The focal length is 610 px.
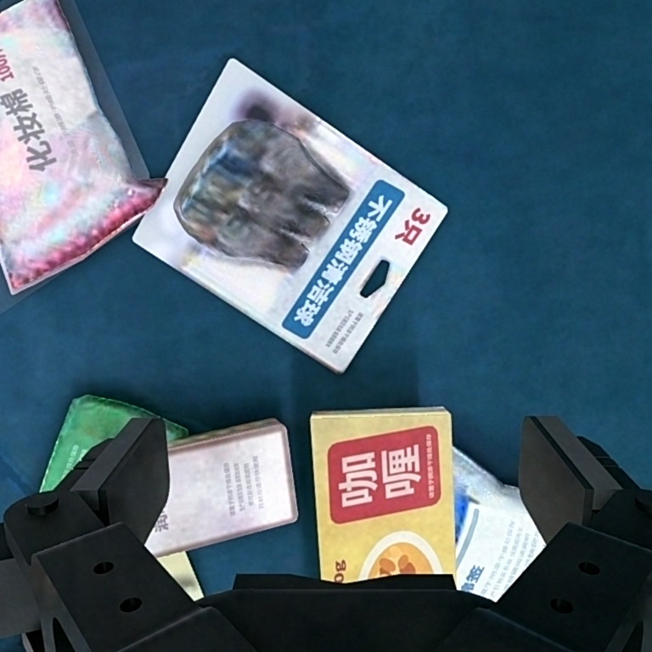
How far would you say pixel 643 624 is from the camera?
7.7 cm

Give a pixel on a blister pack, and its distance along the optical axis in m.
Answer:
(250, 221), 0.368 m

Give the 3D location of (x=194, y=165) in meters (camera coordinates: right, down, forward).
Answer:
(-0.082, -0.100, 0.380)

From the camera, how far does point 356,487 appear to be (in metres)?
0.325

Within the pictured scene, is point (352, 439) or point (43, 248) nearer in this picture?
point (352, 439)

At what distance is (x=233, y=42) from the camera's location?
0.384 metres

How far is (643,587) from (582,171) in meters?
0.357

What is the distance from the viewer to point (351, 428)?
32.4 centimetres

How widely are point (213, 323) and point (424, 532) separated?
181 millimetres

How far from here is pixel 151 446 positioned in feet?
0.444

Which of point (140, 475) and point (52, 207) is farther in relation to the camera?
point (52, 207)

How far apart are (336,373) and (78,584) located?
1.029 ft

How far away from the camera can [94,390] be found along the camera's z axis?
1.289 feet

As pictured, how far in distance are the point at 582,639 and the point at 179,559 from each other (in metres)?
0.364

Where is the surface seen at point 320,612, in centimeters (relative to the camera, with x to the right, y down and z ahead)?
(-0.1, 3.7, 7.8)

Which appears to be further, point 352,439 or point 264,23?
point 264,23

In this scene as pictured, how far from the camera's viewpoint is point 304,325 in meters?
0.386

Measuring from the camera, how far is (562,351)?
386 millimetres
